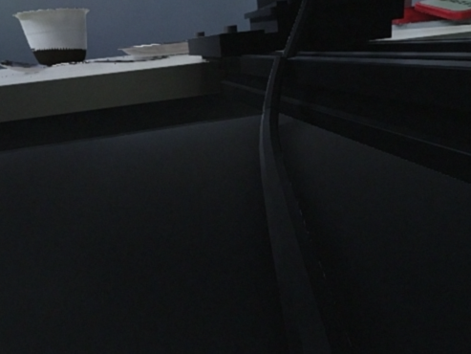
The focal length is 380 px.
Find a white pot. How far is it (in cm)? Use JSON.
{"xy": [45, 31], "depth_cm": 62.1}
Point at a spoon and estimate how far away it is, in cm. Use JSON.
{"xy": [21, 68], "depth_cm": 41.8}
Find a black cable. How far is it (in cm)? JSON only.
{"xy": [316, 324], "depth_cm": 3.8}
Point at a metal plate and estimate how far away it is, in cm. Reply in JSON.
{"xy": [164, 49], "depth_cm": 52.1}
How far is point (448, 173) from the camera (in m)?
0.097
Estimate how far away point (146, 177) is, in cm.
11.0
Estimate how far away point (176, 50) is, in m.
0.524
